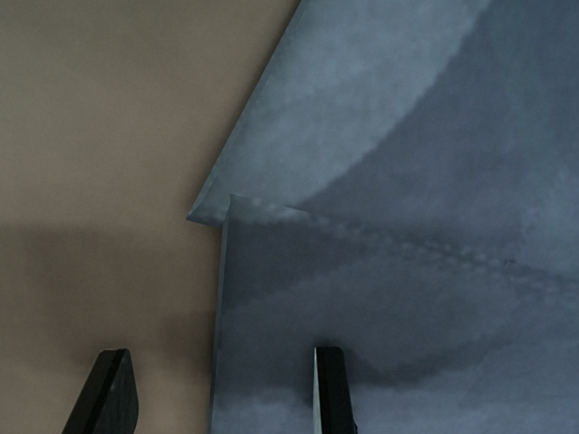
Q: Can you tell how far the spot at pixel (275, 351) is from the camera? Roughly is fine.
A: 12 cm
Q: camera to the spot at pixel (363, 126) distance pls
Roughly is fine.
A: 10 cm
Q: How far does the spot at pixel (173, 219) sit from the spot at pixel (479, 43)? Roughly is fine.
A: 7 cm
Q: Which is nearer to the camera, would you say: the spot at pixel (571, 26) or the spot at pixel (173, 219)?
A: the spot at pixel (571, 26)
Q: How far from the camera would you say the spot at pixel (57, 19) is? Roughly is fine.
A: 10 cm
